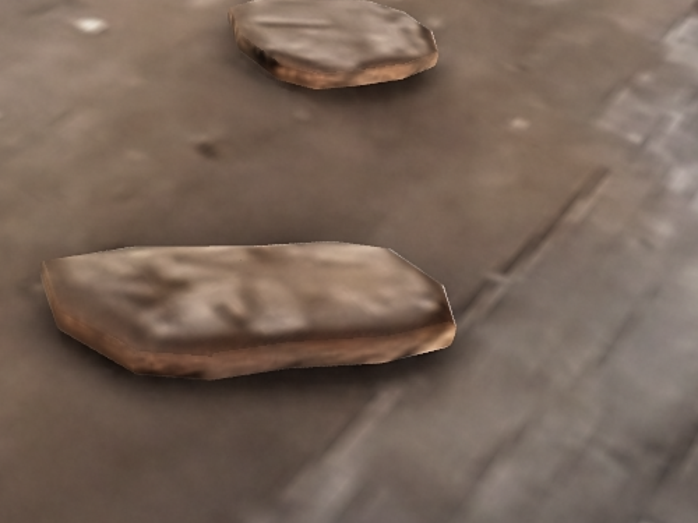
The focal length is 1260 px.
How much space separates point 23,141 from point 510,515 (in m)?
0.079

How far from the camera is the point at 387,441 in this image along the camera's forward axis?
0.138m

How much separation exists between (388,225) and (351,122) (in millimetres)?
21

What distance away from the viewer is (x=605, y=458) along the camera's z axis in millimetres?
143

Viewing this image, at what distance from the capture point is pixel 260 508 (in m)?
0.131

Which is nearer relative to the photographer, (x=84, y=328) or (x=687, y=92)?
(x=84, y=328)

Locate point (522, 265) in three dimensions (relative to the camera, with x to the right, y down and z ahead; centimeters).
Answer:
(2.2, 0.1, 16.1)

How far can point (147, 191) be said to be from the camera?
16.1 centimetres

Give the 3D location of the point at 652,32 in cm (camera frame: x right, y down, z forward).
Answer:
(4.9, -3.7, 20.0)

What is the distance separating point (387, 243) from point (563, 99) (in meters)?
0.043

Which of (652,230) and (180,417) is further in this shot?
(652,230)

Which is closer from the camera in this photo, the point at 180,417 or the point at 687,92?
the point at 180,417

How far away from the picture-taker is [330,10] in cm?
18.5

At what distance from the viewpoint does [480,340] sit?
0.150 meters

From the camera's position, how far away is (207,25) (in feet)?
0.611

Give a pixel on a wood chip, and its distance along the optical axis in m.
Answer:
[233, 293], 0.141 m

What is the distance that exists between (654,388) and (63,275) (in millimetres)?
71

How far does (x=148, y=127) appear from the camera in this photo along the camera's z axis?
17.0cm
